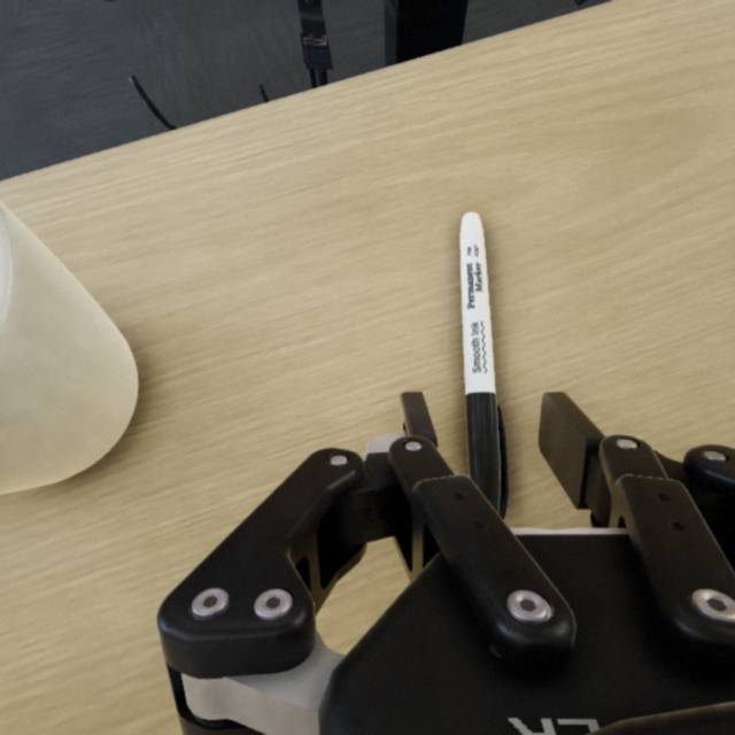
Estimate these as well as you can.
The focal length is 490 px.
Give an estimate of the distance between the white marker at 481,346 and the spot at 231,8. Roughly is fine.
Approximately 147 centimetres
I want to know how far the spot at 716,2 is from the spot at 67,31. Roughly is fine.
Approximately 156 centimetres
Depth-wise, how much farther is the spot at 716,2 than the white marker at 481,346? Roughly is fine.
Approximately 6 centimetres
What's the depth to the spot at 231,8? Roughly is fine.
Approximately 128 centimetres
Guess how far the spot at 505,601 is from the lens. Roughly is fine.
Approximately 7 centimetres
